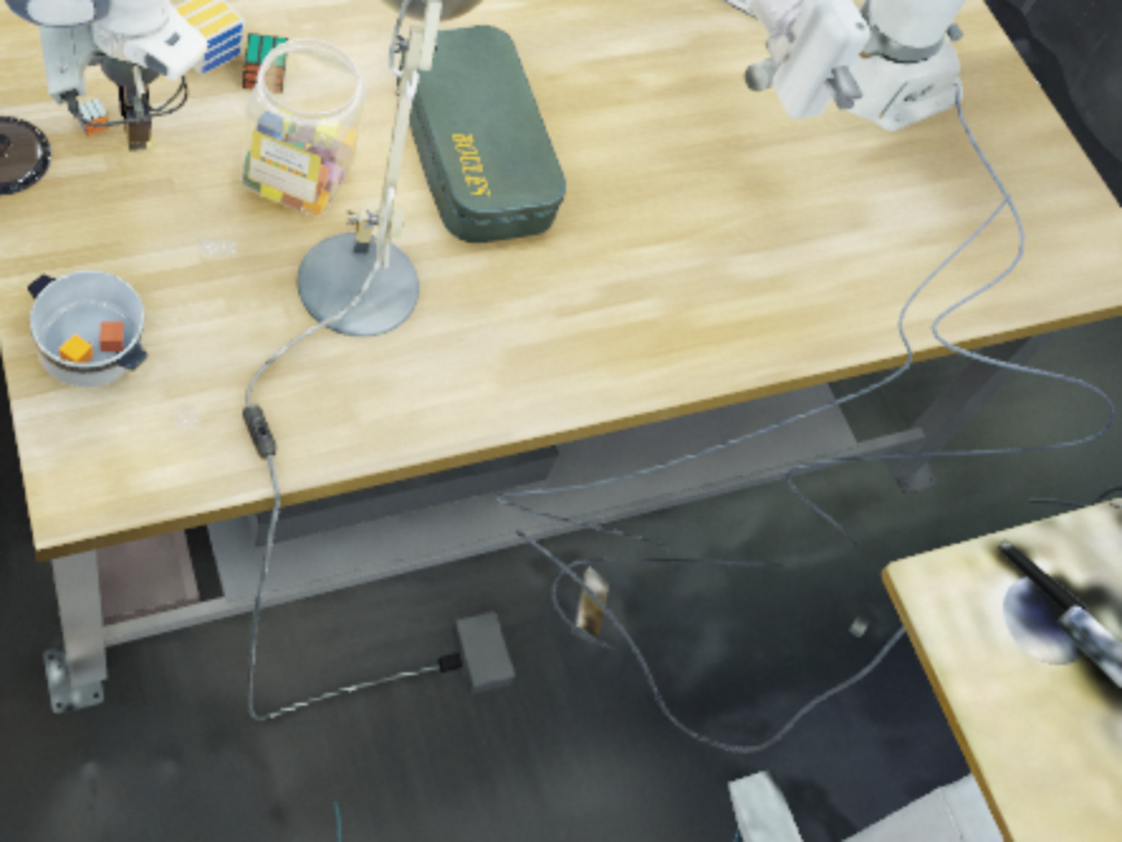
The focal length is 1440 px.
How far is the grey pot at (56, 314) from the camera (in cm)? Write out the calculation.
Real size: about 13.6 cm
Opposite edges: (84, 270), (92, 386)
Apparent size = sqrt((92 - 84)^2 + (386 - 270)^2) = 116 px
Depth = focal length * real size / apparent size = 1440 * 13.6 / 116 = 168.8 cm
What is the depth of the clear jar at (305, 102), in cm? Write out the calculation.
Real size: about 21.0 cm
Opposite edges: (287, 204), (317, 40)
Apparent size = sqrt((317 - 287)^2 + (204 - 40)^2) = 167 px
Depth = focal length * real size / apparent size = 1440 * 21.0 / 167 = 181.1 cm
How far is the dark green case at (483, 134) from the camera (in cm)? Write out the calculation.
Real size: about 17.0 cm
Opposite edges: (419, 158), (540, 113)
Apparent size = sqrt((540 - 419)^2 + (158 - 113)^2) = 129 px
Depth = focal length * real size / apparent size = 1440 * 17.0 / 129 = 189.8 cm
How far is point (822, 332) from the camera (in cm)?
186.3
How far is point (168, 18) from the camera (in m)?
1.639
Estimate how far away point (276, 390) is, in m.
1.672
